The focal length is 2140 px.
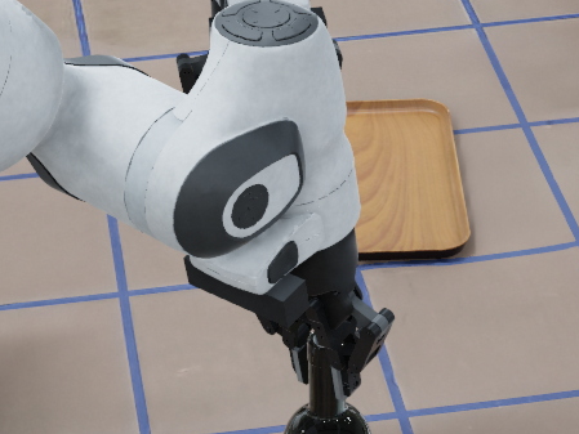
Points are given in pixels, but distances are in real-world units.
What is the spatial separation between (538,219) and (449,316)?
0.20m

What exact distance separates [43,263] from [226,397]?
0.985 feet

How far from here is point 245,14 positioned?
1415mm

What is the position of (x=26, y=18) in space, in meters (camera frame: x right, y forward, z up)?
(-0.148, 1.204, 0.112)

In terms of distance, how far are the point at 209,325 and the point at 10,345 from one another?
196 mm

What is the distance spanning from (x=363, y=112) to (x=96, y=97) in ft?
3.43

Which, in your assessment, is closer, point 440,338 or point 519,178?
point 440,338

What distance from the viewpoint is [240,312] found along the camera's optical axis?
213.6cm

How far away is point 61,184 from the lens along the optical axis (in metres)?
1.45

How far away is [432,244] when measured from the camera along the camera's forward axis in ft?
7.29

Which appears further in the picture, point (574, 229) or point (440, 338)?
point (574, 229)

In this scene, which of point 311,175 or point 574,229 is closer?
point 311,175

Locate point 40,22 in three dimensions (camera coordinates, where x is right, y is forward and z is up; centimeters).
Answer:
(-14.2, 122.5, 11.1)

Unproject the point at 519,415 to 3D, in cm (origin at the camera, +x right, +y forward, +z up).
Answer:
(21.4, 199.0, -18.5)

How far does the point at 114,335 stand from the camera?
2.11 meters

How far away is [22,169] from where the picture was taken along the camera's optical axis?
2.37 meters

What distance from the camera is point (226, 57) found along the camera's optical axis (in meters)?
1.39

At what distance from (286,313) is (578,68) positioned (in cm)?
113.3

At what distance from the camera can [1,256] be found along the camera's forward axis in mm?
2228

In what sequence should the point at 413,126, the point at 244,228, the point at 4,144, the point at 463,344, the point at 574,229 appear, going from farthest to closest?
the point at 413,126, the point at 574,229, the point at 463,344, the point at 244,228, the point at 4,144

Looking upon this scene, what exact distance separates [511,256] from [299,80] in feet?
2.76

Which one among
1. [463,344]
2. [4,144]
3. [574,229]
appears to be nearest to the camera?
[4,144]

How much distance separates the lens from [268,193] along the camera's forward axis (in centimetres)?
139.7
